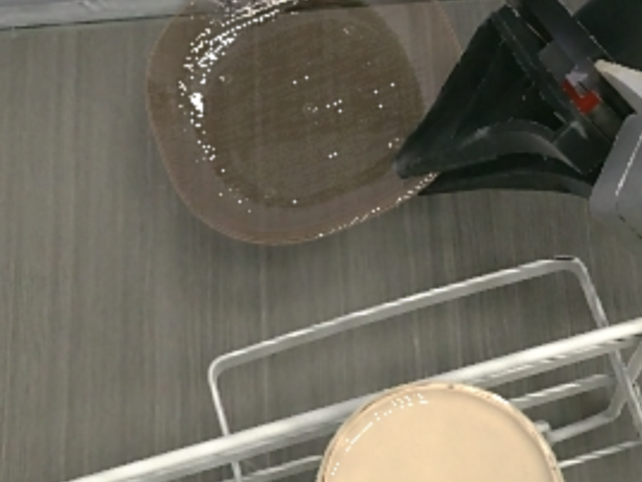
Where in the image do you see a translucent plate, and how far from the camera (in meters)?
(237, 70), 0.592 meters

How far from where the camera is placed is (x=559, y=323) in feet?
1.881

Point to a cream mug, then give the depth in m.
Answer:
[423,466], 0.372 m

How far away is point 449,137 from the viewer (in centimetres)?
53.1

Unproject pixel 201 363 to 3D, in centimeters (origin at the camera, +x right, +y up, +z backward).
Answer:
(-5.7, -5.9, -58.1)

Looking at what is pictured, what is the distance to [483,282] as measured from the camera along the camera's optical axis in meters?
0.509

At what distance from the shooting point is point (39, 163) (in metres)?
0.627

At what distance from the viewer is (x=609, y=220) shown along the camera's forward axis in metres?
0.410

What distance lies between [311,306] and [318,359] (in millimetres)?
26

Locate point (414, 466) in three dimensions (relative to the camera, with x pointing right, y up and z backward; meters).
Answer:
(0.028, -0.068, -0.372)

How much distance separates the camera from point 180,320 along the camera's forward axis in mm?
590

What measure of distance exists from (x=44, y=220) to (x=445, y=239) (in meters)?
0.202

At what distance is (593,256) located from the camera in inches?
22.97

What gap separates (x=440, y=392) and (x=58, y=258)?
287 millimetres

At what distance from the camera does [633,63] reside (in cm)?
46.3
